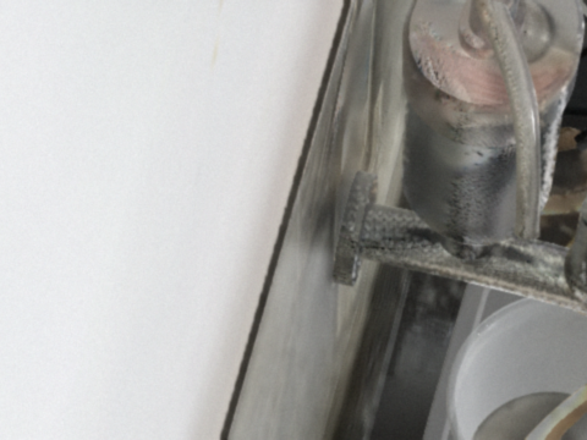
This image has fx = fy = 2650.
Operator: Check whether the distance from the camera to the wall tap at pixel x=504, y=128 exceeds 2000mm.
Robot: No
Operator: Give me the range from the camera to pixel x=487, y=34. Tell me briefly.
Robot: About 922mm.
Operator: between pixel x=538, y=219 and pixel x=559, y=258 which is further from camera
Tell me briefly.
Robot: Pixel x=559, y=258, by depth.
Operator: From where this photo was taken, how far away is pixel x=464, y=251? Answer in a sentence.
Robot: Its depth is about 1088mm.
